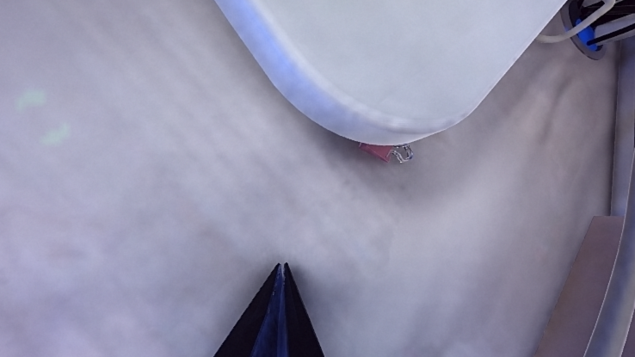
whats closer to the camera the spot at x=147, y=137 or the spot at x=309, y=329
(a) the spot at x=147, y=137
(b) the spot at x=309, y=329
-> (b) the spot at x=309, y=329
closer one? the spot at x=369, y=289 / the spot at x=579, y=52
(a) the spot at x=579, y=52
(b) the spot at x=369, y=289
-> (b) the spot at x=369, y=289
Does the spot at x=54, y=355 lie beyond 50 millimeters of the camera?
(a) No
(b) Yes
-> (b) Yes
Say the depth of the spot at x=620, y=36.
(a) 53 millimeters
(b) 226 millimeters
(c) 469 millimeters
(d) 109 millimeters
-> (b) 226 millimeters
how far apart the spot at x=54, y=355 and the spot at x=369, y=289
(a) 158 millimeters
(b) 111 millimeters
-> (b) 111 millimeters
